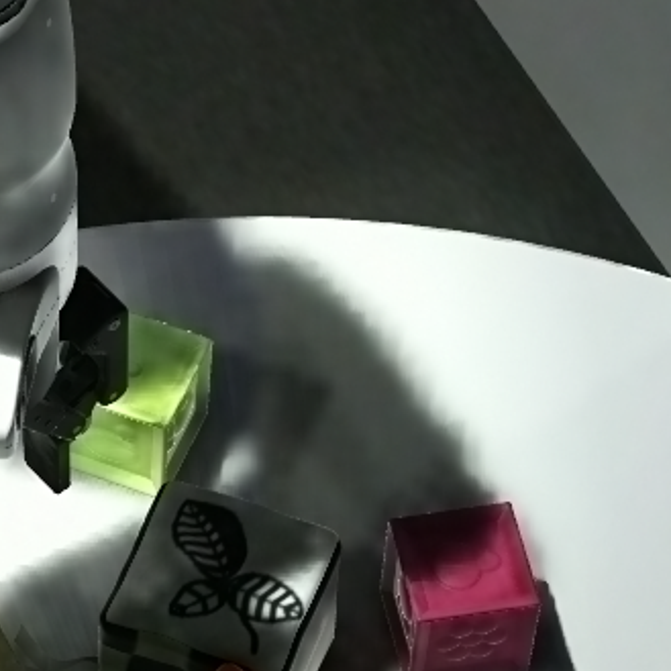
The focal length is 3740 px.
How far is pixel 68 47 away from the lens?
1211mm

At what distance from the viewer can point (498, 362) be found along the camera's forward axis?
5.588ft

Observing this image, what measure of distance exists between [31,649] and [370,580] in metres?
0.168

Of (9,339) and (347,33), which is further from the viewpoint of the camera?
(347,33)

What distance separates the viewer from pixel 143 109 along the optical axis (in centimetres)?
277.4

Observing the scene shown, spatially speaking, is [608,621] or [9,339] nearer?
[9,339]

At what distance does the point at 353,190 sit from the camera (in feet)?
8.988

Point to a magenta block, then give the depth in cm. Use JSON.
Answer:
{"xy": [443, 561], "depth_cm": 156.9}

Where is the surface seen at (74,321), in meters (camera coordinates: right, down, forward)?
(-0.098, -0.005, 1.396)

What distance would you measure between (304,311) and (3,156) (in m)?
0.515

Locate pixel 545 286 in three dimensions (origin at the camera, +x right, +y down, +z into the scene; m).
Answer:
(0.097, -0.023, 1.733)

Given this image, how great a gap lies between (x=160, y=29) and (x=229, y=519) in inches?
52.28

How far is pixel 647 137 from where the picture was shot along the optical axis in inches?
104.56

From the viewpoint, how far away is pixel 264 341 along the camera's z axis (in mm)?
1701

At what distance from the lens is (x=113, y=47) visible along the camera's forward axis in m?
2.810

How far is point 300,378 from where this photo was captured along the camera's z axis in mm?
1690

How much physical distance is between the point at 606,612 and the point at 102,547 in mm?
221
